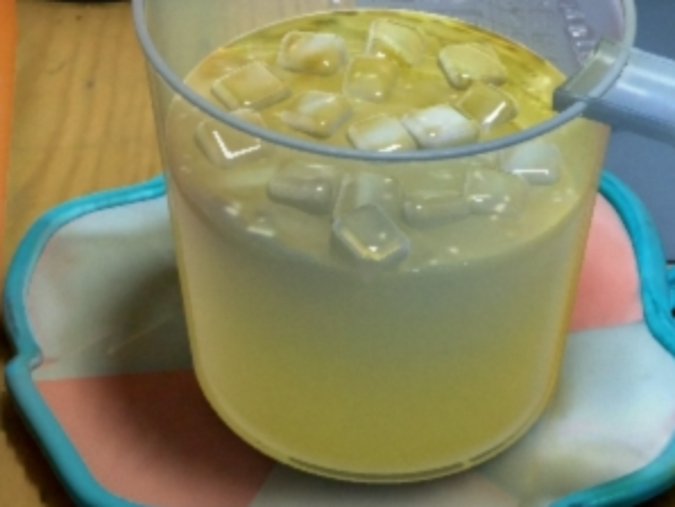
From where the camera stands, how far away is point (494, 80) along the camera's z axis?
28.39 inches

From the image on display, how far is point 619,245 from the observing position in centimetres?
78.5

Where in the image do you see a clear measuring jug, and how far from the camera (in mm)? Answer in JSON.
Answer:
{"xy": [329, 295], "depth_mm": 667}

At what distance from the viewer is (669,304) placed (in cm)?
76.9

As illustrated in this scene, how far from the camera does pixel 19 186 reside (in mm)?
824

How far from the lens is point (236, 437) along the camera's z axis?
2.387ft

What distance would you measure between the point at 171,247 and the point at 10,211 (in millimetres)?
58

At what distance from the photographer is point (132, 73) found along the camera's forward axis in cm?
87.0

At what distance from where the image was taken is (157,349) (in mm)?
753

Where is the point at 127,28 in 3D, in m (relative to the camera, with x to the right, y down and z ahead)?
(-0.068, -0.073, 0.890)

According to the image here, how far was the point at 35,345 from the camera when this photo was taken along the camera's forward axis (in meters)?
0.750

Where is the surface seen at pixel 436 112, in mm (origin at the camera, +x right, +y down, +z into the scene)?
(25, -37, 706)

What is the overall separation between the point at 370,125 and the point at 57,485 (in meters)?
0.128
